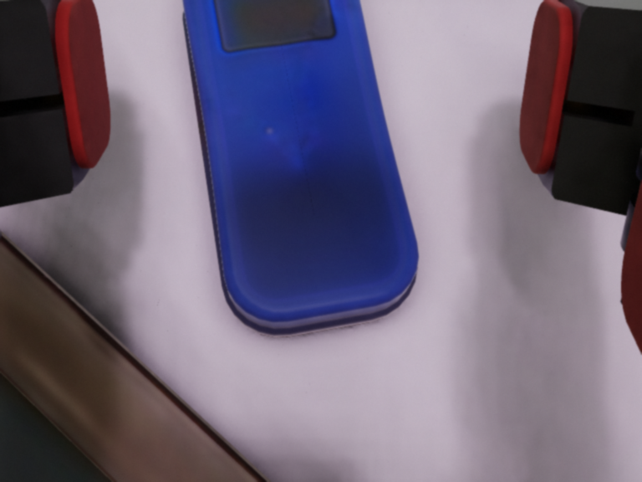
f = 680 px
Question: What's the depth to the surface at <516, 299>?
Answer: 7.9 inches, roughly.

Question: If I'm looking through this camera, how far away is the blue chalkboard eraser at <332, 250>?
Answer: It's about 7.1 inches away.

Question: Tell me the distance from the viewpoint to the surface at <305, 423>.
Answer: The surface at <305, 423> sits about 7.4 inches away.

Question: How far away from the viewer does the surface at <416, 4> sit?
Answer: Close to 9.0 inches.

